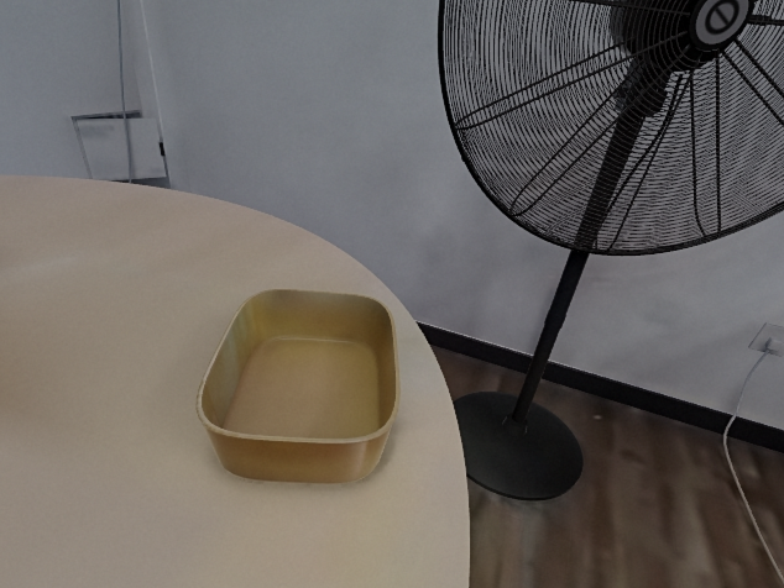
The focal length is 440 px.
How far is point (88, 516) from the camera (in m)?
0.234
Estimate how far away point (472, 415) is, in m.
1.351
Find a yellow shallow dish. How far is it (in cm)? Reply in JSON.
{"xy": [324, 348], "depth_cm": 37.5}
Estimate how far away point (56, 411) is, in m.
0.292
